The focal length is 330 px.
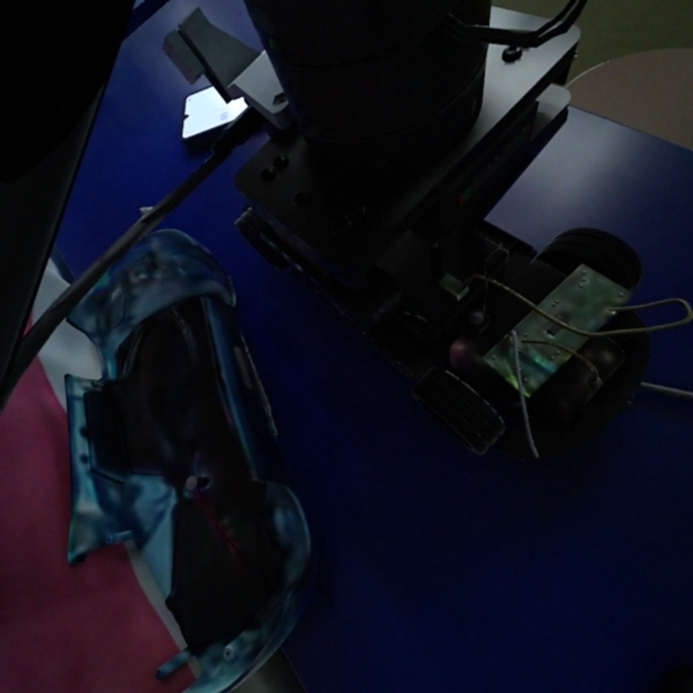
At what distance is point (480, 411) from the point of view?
5.45 inches

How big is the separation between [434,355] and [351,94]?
130 millimetres

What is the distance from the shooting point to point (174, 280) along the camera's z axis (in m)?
0.261

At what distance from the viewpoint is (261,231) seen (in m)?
0.136

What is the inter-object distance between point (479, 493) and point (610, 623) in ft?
0.250

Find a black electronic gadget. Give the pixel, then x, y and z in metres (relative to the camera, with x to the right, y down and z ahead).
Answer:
(540, 310), at (0.071, -0.013, 0.123)

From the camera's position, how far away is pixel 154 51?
46.9 centimetres

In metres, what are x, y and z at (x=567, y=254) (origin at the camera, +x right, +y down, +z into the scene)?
(0.099, -0.042, 0.150)

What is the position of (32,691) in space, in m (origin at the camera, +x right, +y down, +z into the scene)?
(-0.117, 0.128, 0.124)

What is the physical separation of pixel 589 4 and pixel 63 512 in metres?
2.041

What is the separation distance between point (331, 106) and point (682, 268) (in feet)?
0.782

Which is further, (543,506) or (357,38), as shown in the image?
(543,506)

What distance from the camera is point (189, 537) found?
0.691 feet

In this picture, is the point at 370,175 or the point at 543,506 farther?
the point at 543,506

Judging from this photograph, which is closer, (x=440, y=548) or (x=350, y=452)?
(x=440, y=548)

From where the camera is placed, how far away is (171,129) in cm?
39.4

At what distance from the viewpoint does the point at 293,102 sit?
8.9 cm

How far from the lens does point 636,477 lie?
0.174 meters
